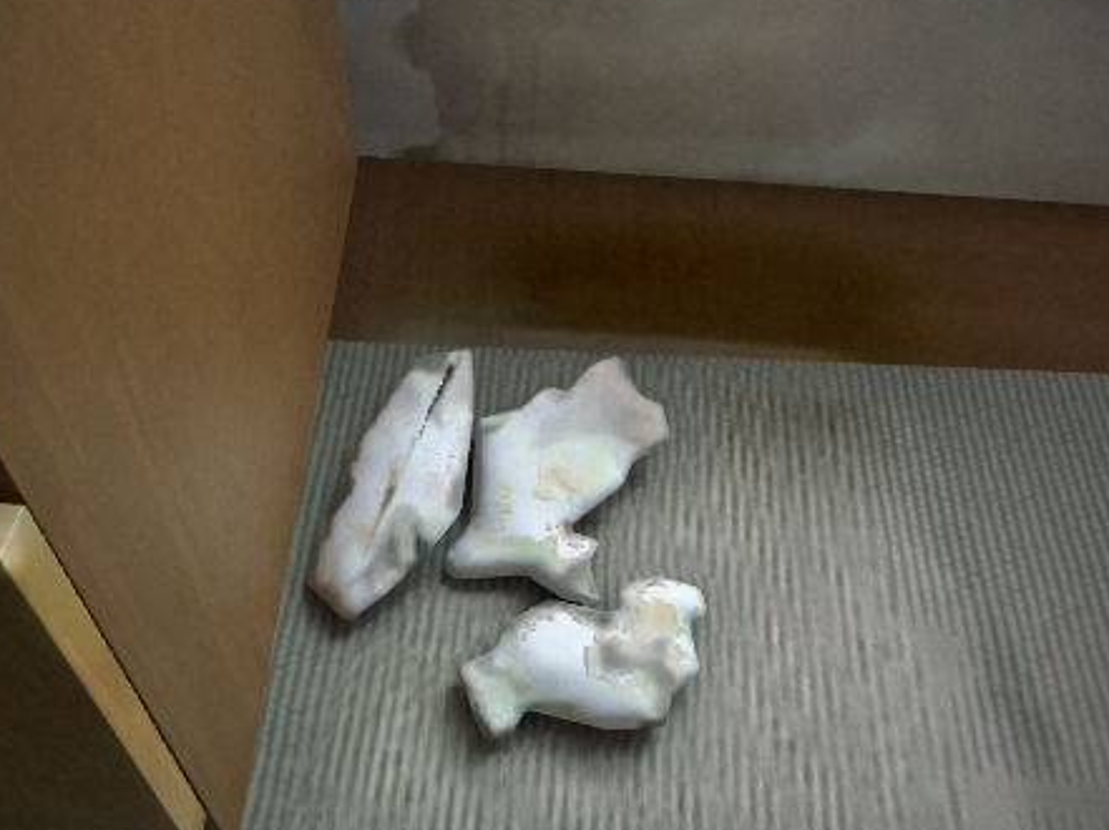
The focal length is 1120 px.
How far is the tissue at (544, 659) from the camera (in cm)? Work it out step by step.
Actual span ≈ 10.6 cm
Edge pixels: (463, 665), (693, 649)
Apparent span = √((693 − 463)² + (665 − 649)²) = 231 px
Distance = focal length × actual span ÷ apparent span = 1120 × 10.6 ÷ 231 = 51.4 cm
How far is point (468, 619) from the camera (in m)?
0.55
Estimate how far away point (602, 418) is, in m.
0.58
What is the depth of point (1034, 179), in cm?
74.4
